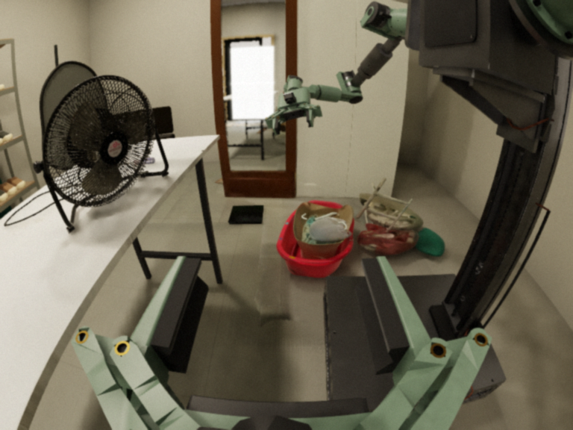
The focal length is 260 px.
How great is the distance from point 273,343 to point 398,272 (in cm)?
88.3

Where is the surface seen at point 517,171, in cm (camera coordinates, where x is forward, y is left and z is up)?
(45.3, -55.1, 10.4)

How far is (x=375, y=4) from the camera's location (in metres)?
0.59

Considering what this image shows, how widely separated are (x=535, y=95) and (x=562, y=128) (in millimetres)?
186

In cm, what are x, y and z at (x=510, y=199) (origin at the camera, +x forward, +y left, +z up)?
(50.9, -58.1, 4.0)

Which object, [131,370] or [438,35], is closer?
[131,370]

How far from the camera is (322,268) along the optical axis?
4.653ft

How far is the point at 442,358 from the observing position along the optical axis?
6.5cm

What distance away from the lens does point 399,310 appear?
0.298 feet

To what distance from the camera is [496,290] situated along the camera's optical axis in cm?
59.9

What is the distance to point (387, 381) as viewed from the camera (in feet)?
1.96

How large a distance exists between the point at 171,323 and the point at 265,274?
4.838 ft

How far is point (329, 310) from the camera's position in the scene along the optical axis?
33.20 inches

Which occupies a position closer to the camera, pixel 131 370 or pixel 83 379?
pixel 131 370

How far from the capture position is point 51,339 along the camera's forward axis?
0.22 m

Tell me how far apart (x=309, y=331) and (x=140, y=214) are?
964mm

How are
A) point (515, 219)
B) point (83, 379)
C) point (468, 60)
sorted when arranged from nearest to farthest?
point (468, 60), point (515, 219), point (83, 379)
